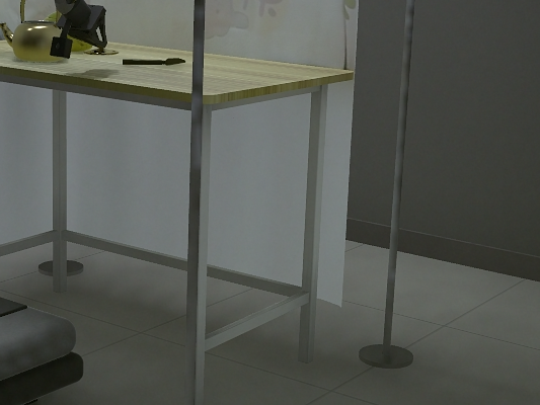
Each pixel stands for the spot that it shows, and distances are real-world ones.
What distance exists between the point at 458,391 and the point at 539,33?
1.30 meters

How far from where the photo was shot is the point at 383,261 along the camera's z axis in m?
3.78

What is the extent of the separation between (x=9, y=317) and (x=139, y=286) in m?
0.92

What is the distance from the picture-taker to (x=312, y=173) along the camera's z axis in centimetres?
275.1

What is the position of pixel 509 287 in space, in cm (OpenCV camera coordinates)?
(75.1, 26.6, 356.1)

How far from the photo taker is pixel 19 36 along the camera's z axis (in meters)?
2.62

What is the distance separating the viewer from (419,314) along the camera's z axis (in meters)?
3.27

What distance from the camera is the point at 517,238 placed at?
365.7 cm

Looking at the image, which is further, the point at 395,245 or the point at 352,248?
the point at 352,248

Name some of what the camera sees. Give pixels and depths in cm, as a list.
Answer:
- black tea scoop [135,62]: 265.2 cm

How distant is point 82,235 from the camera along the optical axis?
323.8cm

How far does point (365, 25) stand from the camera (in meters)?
3.84

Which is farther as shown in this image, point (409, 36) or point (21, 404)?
point (409, 36)

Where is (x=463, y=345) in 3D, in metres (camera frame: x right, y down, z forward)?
(0.518, 0.384, 3.034)

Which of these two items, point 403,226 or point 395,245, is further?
point 403,226

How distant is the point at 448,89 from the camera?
3706 millimetres

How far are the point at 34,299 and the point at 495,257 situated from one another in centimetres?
148.4

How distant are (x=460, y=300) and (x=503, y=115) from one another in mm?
628
